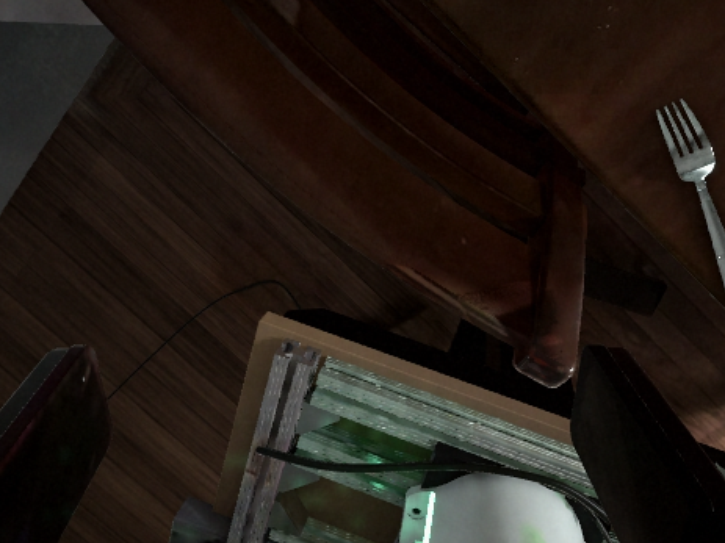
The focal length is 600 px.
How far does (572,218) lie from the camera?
457 millimetres

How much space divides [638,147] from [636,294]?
0.781m

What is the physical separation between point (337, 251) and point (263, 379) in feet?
2.584

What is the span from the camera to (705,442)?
138.4 centimetres

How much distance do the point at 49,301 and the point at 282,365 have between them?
127.9 cm

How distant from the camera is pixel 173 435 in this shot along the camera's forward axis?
1.681 m

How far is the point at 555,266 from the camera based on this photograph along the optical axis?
404 millimetres

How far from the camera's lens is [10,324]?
1.653 m

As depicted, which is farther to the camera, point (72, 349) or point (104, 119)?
point (104, 119)

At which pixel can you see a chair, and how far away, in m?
(458, 244), 0.396 m

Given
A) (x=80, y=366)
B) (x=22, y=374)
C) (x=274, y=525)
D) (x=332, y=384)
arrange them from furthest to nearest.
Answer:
1. (x=22, y=374)
2. (x=274, y=525)
3. (x=332, y=384)
4. (x=80, y=366)

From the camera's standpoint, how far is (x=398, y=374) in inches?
23.17

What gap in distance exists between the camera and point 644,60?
18.14 inches

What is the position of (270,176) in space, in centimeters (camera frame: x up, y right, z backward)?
(5.9, -5.7, -36.9)

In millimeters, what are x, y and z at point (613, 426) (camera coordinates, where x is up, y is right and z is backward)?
(-24, 39, -93)

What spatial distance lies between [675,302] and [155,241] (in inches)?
47.22

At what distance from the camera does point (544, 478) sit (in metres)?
0.530

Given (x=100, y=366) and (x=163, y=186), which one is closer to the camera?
(x=163, y=186)
